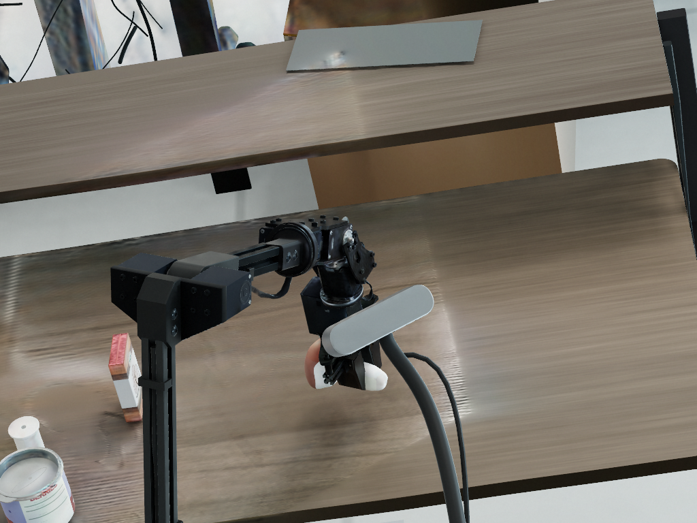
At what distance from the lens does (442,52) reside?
243.2cm

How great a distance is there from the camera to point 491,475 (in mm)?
2140

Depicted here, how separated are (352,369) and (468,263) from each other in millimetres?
260

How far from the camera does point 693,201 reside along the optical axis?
96.09 inches

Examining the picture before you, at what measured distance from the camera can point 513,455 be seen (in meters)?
2.15

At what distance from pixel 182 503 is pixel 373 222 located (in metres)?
0.43

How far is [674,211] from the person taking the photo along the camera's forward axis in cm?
239.0

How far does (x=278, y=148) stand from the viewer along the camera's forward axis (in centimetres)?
235.6

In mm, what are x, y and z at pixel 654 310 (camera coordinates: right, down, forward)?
(297, 47, 2277)

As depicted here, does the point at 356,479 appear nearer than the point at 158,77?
Yes

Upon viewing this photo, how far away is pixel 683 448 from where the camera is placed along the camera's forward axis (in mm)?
2123

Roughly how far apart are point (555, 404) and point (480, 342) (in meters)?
0.12

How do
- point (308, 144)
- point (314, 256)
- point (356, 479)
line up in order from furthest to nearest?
point (308, 144)
point (356, 479)
point (314, 256)

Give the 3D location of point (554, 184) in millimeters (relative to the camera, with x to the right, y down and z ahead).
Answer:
(216, -80, 2459)

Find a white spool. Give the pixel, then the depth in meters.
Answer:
[26,430], 2.225 meters

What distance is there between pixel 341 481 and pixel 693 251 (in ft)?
1.45

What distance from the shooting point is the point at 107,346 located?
238.2 cm

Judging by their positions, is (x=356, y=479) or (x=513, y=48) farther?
(x=513, y=48)
